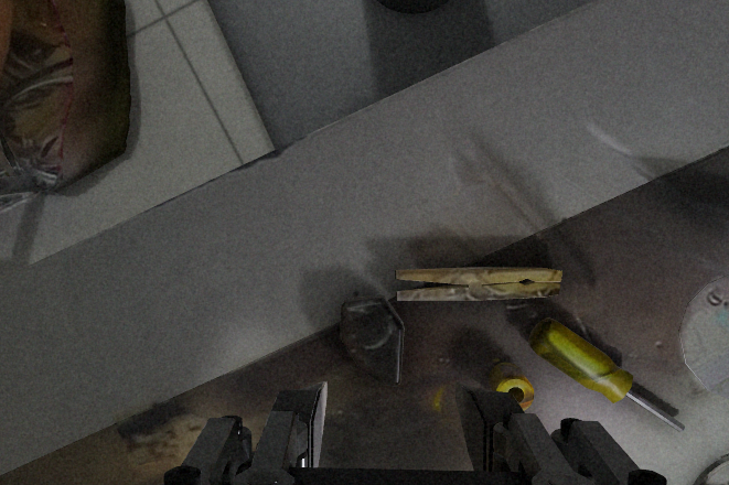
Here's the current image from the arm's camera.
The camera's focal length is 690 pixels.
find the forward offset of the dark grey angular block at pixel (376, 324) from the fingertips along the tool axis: 8.2 centimeters
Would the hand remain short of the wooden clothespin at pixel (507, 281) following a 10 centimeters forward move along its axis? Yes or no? no
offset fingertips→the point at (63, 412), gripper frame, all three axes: left: 15.3 centimeters, down: 4.1 centimeters, forward: 9.8 centimeters
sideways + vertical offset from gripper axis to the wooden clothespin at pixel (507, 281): right: 5.5 centimeters, up: 2.4 centimeters
